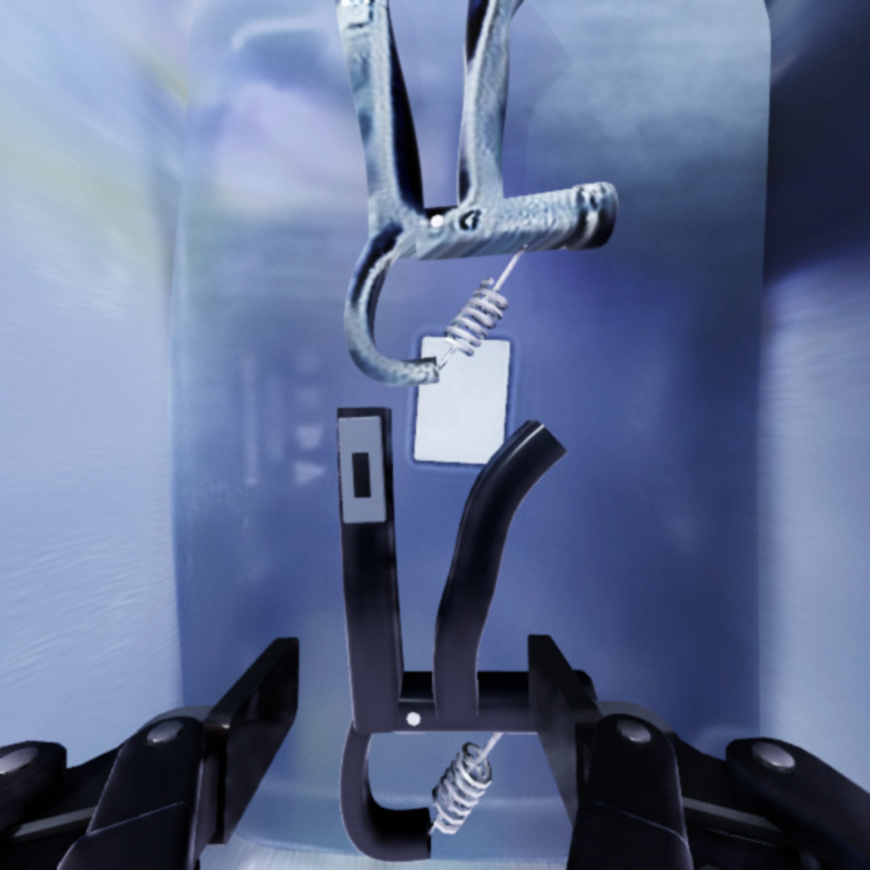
(1) What distance along the pointing axis separates the jaws from the surface at (431, 703) in centimetres? Tell me briefly.
Solution: I'd say 1.0 cm.
(2) Teleop check — nudging the hand 6.5 cm forward, would it still be short of the surface at (219, 850)? (Y/N)
Solution: N
(3) Say whether the arm needs to shift left or right to align with the surface at (385, 867). Tell me briefly.
Solution: Left, as far as I can tell.
